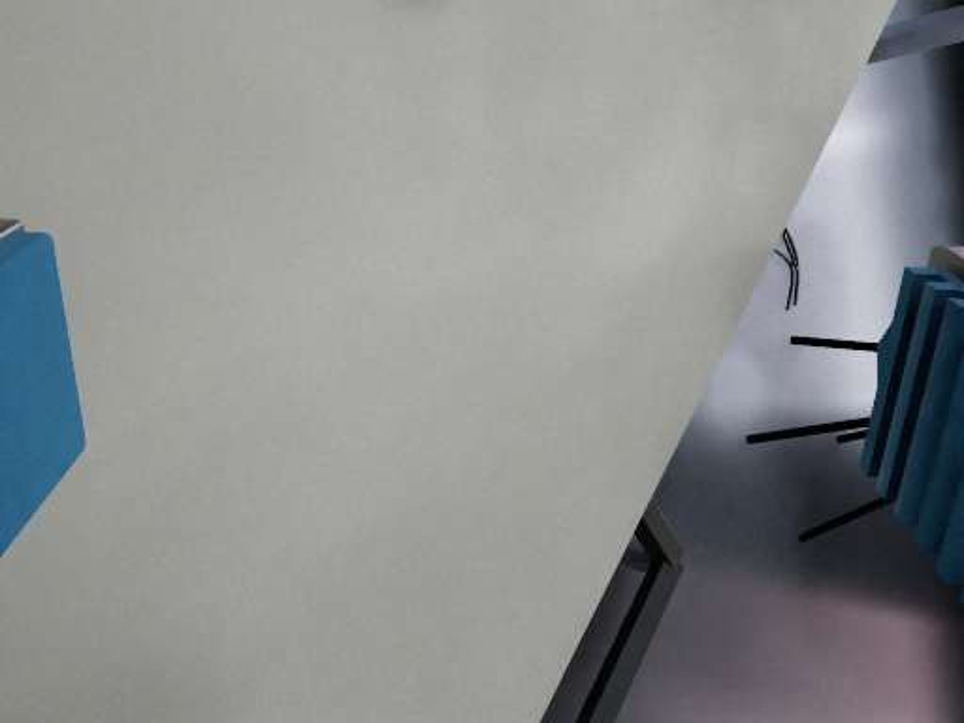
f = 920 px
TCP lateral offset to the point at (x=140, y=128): 7.0 cm left
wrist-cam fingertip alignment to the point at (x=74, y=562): 7.9 cm left; 7.6 cm down
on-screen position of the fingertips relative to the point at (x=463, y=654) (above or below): above
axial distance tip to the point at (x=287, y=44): 15.4 cm
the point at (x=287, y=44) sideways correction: 4.5 cm left
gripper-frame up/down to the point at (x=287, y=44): 1.3 cm up
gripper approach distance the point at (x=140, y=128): 11.9 cm
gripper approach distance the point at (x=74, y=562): 7.3 cm
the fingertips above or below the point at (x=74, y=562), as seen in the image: above
